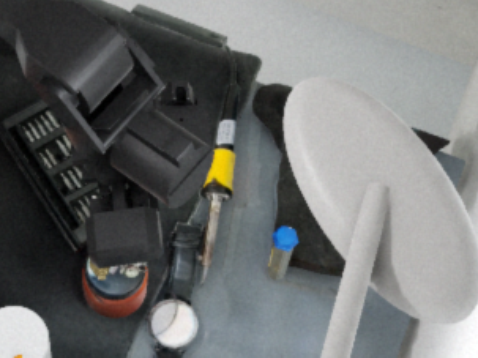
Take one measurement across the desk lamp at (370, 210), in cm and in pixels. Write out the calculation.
Physical size ≈ 7.6 cm
Edge pixels: (317, 219), (458, 196)
Apparent size = √((458 - 317)² + (219 - 196)²) = 143 px
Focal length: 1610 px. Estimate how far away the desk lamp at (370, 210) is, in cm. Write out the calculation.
Distance = focal length · physical size / apparent size = 1610 · 7.6 / 143 = 85.6 cm
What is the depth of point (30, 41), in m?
1.224
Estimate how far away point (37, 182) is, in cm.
159.2
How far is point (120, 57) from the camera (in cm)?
122.6
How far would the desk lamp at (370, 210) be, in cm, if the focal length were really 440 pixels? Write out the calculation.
Distance = focal length · physical size / apparent size = 440 · 7.6 / 143 = 23.4 cm
